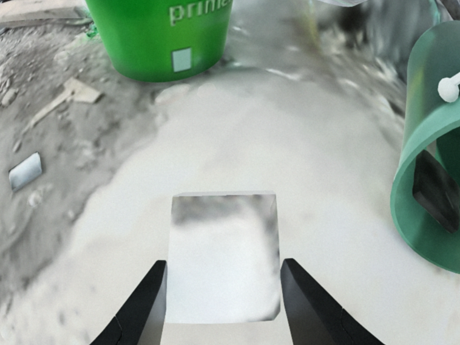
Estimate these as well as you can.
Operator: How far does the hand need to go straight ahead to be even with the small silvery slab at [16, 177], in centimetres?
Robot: 13.9 centimetres
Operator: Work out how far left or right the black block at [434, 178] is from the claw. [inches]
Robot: 8.3 inches right
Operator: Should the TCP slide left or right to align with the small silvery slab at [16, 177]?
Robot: left
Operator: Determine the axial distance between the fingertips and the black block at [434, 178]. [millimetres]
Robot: 73 millimetres
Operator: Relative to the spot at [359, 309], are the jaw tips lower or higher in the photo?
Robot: higher
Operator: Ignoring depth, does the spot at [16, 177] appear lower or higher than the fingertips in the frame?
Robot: higher
